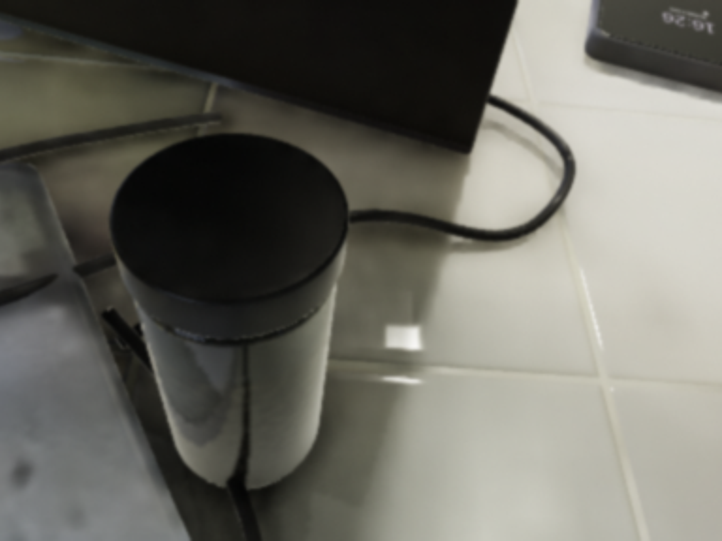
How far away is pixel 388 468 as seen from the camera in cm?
18.4

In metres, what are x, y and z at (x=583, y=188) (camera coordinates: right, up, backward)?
(0.096, 0.035, -0.273)

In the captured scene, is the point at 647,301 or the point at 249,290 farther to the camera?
the point at 647,301

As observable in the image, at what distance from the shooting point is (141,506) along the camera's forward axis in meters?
0.15

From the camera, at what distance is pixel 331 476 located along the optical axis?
181mm

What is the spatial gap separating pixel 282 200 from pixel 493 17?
0.12 metres

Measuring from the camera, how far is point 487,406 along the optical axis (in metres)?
0.20

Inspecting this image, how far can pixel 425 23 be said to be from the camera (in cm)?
21.1

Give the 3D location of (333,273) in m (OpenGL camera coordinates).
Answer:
(-0.005, -0.001, -0.117)

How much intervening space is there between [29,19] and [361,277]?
8.11 inches

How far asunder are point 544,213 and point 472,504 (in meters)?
0.12

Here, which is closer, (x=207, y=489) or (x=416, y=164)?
(x=207, y=489)

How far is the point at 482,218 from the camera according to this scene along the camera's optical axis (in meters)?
0.26

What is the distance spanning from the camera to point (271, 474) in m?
0.17

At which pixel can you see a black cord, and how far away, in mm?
[109,136], 257 mm

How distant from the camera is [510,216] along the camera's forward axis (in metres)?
0.26

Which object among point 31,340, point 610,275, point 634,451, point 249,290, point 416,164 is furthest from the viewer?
point 416,164

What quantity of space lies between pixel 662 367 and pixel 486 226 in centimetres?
8.1
